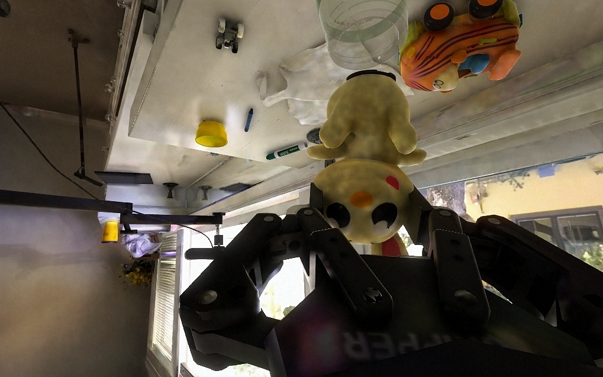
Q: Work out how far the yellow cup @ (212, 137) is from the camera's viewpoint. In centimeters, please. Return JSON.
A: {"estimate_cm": 52}
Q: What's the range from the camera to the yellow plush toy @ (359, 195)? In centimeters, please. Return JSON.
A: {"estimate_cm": 13}
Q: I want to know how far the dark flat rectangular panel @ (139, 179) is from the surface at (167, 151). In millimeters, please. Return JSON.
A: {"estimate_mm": 489}
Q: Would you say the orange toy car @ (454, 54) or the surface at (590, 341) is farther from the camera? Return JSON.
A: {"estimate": "orange toy car @ (454, 54)"}
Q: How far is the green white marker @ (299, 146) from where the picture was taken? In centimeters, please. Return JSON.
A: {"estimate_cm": 60}
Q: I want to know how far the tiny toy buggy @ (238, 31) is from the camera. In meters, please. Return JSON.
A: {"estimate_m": 0.28}
